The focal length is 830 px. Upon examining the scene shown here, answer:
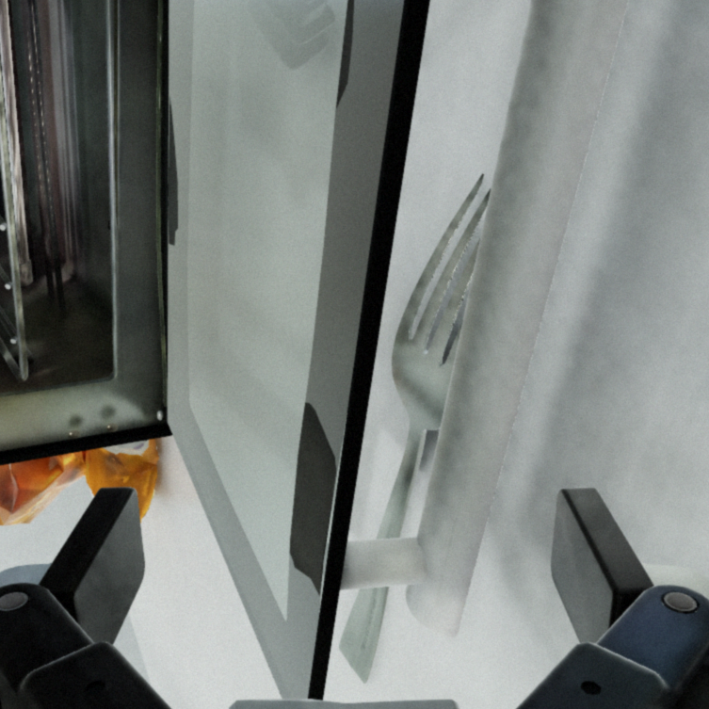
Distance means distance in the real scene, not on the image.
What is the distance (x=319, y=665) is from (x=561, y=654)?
0.220 feet

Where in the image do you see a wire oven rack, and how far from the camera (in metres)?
(0, 126), 0.286 metres

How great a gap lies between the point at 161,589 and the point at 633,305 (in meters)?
0.41

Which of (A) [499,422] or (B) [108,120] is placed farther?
(B) [108,120]

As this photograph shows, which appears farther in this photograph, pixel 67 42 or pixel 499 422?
pixel 67 42

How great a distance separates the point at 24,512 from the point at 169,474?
0.08 metres

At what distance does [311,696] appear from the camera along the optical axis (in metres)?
0.23

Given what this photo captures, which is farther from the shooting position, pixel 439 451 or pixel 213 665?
pixel 213 665

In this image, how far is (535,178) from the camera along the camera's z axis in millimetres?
169

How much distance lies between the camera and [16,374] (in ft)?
1.14

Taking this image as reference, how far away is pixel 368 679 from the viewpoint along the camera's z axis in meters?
0.32

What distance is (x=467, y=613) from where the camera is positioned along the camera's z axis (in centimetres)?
26.2

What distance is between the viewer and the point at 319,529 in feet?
0.68

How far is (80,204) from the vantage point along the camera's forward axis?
1.348 feet

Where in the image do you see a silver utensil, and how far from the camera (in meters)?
[416, 364], 0.240 meters

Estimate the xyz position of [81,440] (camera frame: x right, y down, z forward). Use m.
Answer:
(-0.119, 0.037, 0.363)

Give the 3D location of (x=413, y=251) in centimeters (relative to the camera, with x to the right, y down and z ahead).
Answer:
(1.8, -3.1, 25.0)

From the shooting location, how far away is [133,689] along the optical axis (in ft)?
0.33

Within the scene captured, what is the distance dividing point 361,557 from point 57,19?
11.71 inches
